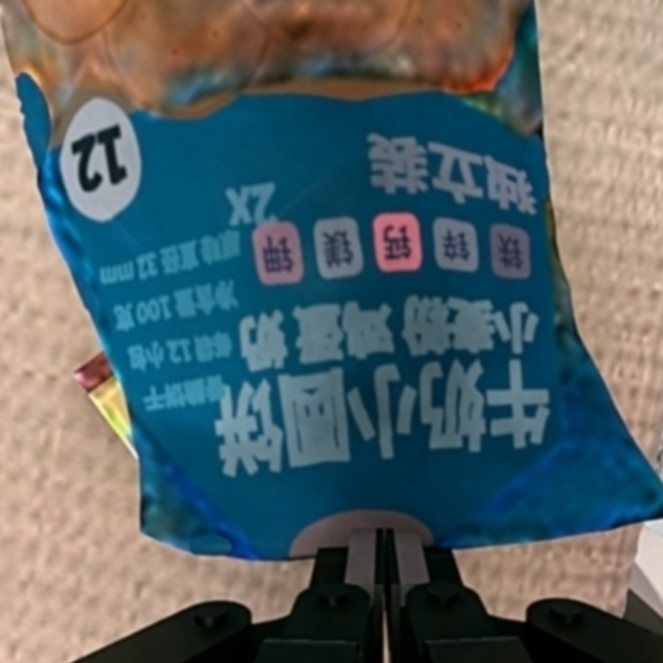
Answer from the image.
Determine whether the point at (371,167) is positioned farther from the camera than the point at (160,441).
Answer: no
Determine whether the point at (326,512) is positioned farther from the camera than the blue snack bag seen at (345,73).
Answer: yes
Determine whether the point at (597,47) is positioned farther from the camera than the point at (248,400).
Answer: yes
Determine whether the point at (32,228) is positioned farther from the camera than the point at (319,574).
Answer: yes
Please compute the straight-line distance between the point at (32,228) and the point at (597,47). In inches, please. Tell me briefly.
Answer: My estimate is 8.1 inches.
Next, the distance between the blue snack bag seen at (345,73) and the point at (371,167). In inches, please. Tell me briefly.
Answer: I'd say 0.6 inches.
